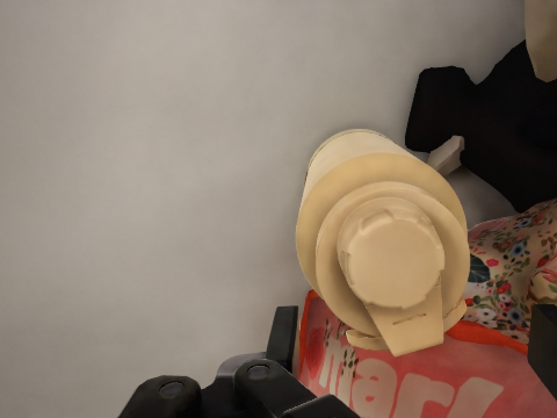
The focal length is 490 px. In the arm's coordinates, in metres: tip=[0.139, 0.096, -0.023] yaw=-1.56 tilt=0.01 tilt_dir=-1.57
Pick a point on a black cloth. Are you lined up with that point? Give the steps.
Black cloth: at (537, 134)
Spot straight below the gripper: (401, 296)
Offset right in the image ≈ 0.135 m
Offset up in the image ≈ 0.050 m
Image right, in the arm's axes = (cos(yaw), sin(yaw)) = (cos(-1.56), sin(-1.56)) = (0.011, -1.000)
Image up, in the arm's axes = (-sin(yaw), cos(yaw)) = (1.000, 0.011)
Move = offset right · image right + offset up · image up = 0.135 · (0.011, -1.000) + 0.050 · (1.000, 0.011) = (0.051, -0.134) m
New position = tip + move = (0.139, 0.096) + (0.051, -0.134) = (0.190, -0.038) m
Length of the move = √(0.051² + (-0.134)²) = 0.143 m
Lined up (within 0.02 m)? 0.143 ≥ 0.02, so no
